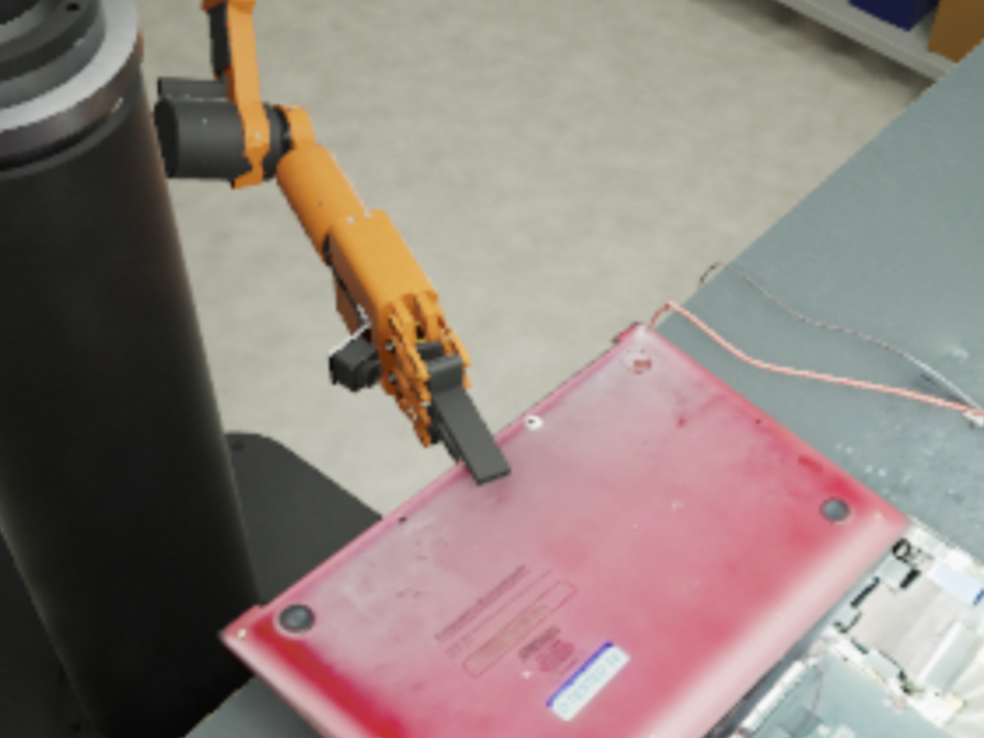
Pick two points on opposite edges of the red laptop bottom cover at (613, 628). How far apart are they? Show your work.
Physical size ≈ 21.7 cm
Endpoints: (452, 467), (712, 727)
Size in the image = √((712 − 452)² + (727 − 467)²) = 368 px
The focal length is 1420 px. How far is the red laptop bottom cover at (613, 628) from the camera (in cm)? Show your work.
Distance = focal length × physical size ÷ size in the image = 1420 × 21.7 ÷ 368 = 83.7 cm
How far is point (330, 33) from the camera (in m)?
2.391
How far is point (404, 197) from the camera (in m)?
2.160
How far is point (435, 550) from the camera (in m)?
0.798
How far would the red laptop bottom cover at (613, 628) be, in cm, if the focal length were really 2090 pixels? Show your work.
Distance = focal length × physical size ÷ size in the image = 2090 × 21.7 ÷ 368 = 123.2 cm
